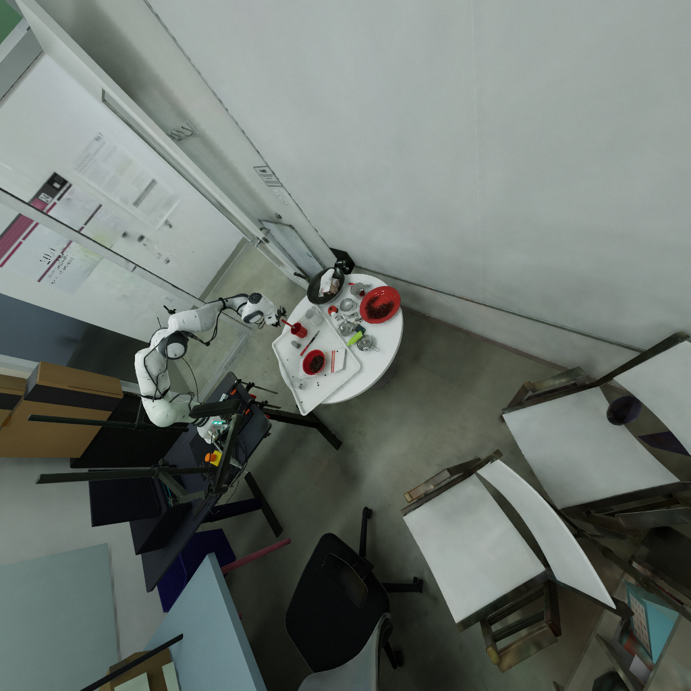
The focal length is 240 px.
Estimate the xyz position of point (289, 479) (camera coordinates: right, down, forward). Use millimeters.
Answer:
(-495, 1176, 2100)

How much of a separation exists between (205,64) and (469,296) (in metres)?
1.596

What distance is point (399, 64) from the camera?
0.608 meters

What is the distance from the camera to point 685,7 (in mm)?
350

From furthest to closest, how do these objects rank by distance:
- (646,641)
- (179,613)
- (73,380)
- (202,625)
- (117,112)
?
(73,380) > (117,112) > (179,613) > (202,625) > (646,641)

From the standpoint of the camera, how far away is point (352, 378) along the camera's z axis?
1349mm

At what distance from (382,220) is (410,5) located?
71.0cm

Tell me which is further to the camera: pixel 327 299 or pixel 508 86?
pixel 327 299

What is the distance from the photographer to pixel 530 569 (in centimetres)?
99.1

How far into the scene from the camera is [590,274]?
804 mm

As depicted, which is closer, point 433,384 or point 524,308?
point 524,308

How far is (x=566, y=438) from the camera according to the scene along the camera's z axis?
42.96 inches

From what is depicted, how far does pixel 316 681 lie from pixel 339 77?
2266mm

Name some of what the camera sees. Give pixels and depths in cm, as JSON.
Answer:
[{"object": "white tray", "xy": [312, 397], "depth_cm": 142.4}, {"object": "office chair", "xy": [329, 585], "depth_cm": 125.6}, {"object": "large red plate", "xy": [389, 292], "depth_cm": 143.9}]

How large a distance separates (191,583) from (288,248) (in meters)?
2.655

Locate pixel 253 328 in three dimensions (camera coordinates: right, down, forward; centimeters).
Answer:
(-123.7, -22.2, 321.2)

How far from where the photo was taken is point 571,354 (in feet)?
4.175

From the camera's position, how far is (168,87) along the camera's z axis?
4.265ft
